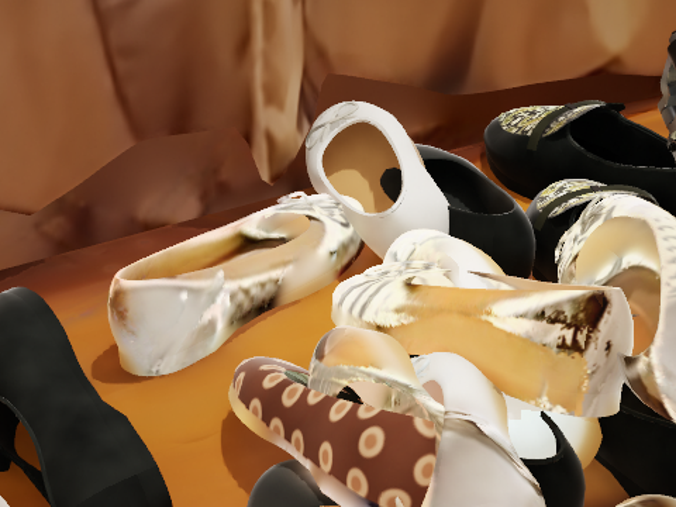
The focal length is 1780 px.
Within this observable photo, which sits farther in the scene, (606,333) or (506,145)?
(506,145)

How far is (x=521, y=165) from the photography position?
4.142 ft

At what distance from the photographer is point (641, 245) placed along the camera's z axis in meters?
1.02

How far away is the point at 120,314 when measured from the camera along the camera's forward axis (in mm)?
1070

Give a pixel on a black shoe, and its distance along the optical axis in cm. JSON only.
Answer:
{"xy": [9, 371], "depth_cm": 98.0}

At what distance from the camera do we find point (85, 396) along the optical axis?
962 mm

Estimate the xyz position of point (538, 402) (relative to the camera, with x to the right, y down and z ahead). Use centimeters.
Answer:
(10.1, 7.5, 90.1)

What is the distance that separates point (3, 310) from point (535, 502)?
0.35 metres

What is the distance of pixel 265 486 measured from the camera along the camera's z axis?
3.025 feet

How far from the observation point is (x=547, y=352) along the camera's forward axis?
89.1cm

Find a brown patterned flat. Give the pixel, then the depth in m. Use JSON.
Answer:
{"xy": [361, 454], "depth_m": 0.865}

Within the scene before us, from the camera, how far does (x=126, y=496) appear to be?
0.91 metres

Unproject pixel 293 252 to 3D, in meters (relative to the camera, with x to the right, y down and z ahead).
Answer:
(-0.029, 0.000, 1.147)

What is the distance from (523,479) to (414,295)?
17.2 centimetres

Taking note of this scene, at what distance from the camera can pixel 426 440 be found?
33.74 inches

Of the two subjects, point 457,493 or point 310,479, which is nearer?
point 457,493

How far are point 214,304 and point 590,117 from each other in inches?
14.32

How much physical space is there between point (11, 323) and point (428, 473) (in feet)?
0.91

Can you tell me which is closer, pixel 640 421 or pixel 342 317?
pixel 640 421
